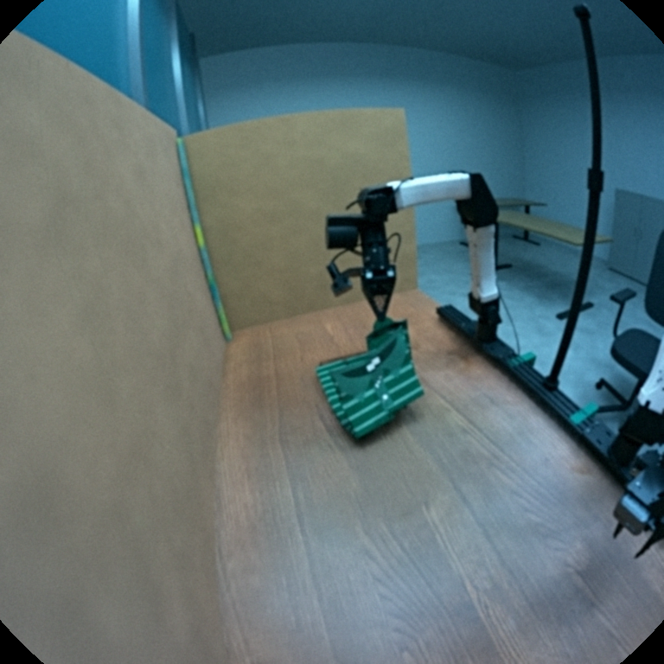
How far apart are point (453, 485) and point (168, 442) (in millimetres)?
495

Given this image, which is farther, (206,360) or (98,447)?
(206,360)

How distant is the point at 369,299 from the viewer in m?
0.586

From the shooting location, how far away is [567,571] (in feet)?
0.866

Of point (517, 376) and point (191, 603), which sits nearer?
point (191, 603)

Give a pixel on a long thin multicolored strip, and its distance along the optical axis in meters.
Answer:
(228, 335), 1.061 meters

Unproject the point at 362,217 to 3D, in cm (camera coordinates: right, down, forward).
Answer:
(6.0, -22.5, 56.5)

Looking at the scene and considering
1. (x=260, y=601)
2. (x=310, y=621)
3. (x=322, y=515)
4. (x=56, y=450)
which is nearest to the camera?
(x=56, y=450)

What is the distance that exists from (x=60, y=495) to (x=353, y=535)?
0.428 metres

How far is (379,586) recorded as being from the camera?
1.108 feet

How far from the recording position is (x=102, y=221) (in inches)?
12.64

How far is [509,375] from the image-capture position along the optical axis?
69.9 cm

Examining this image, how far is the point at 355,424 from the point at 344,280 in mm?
283

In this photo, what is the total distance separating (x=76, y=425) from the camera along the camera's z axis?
208 mm

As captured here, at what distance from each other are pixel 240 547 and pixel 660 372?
2.494 ft

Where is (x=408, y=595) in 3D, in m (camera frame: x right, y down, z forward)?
(0.112, 0.387, 0.317)

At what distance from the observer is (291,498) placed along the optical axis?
0.504 metres

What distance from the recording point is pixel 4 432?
0.116 metres
